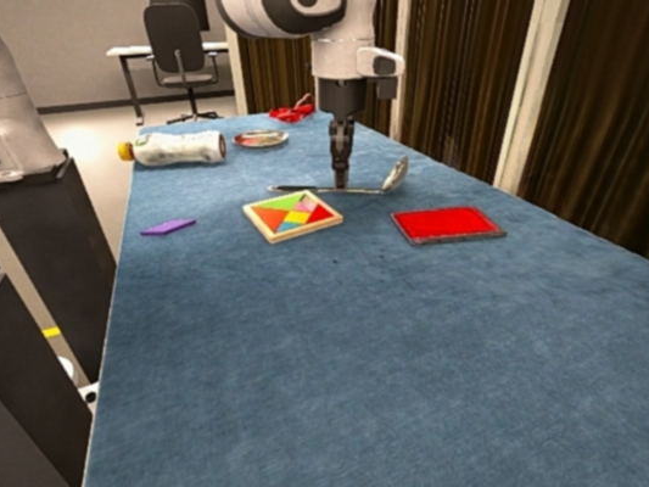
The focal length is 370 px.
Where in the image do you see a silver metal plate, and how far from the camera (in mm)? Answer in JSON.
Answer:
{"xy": [257, 141], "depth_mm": 910}

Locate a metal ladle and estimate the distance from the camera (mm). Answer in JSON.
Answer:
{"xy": [399, 166], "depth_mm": 640}

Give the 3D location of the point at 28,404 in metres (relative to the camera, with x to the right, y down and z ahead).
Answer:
(-0.359, 0.196, 0.446)

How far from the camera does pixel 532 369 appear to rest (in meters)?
0.311

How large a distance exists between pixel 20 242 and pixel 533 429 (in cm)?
96.3

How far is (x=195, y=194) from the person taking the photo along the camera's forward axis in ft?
2.134

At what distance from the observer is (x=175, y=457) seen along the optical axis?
259 millimetres

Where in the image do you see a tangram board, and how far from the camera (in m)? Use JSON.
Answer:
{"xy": [308, 199], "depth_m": 0.611}

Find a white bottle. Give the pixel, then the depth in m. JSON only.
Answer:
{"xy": [192, 151], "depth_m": 0.759}

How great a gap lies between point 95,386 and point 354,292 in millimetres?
868

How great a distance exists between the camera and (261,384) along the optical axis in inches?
12.13

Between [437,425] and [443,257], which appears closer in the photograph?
[437,425]

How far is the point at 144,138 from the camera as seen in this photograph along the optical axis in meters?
0.751

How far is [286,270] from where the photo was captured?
44.4 cm

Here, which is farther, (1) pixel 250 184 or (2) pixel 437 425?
(1) pixel 250 184

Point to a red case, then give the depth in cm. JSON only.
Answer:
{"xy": [421, 220], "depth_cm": 52.1}

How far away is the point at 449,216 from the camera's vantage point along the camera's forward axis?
530 millimetres

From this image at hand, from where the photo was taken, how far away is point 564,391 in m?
0.292

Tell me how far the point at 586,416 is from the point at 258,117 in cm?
108.8

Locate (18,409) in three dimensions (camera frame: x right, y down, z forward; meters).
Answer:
(-0.353, 0.192, 0.425)

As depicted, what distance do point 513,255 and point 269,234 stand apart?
0.317 meters

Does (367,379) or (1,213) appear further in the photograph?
(1,213)
